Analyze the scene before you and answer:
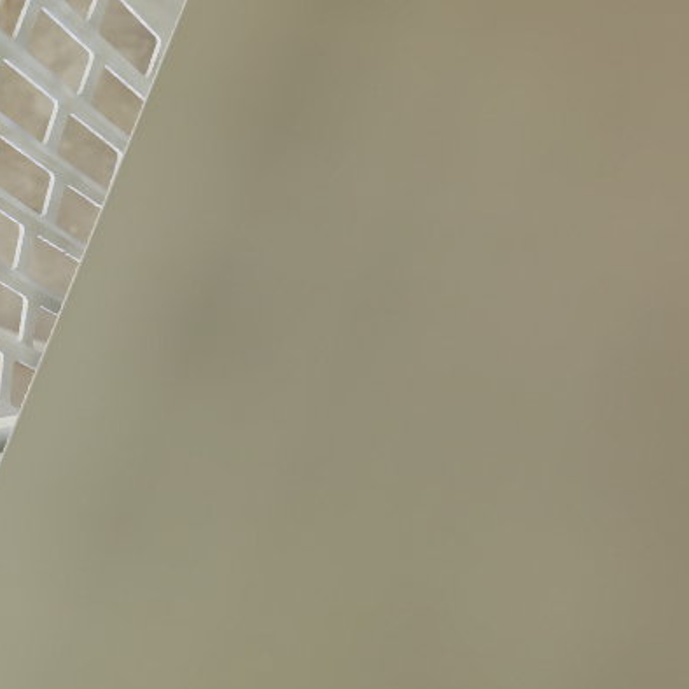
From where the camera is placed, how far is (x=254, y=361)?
849 mm

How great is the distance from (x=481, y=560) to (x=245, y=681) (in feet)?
0.162

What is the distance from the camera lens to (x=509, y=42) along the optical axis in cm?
85.4

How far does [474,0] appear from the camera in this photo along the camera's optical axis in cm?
85.8

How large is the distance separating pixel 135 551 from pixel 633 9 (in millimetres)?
139

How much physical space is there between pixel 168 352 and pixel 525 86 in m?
0.085

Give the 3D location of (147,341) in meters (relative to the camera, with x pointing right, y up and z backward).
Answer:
(-0.038, 0.000, -0.855)

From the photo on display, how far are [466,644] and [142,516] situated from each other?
68 millimetres

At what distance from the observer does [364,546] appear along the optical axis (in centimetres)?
83.5

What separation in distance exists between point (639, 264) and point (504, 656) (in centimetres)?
7.8

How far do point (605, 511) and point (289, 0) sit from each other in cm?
12.0

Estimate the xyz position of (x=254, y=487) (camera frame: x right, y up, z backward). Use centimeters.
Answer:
(-1.7, -2.7, -84.3)

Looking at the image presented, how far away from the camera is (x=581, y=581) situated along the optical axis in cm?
82.5

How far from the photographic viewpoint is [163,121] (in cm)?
86.6

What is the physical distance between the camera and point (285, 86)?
862 millimetres

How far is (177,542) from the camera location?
844 millimetres

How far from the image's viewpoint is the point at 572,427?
832 millimetres

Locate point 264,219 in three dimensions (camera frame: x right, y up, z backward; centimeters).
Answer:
(-1.5, 2.4, -85.6)
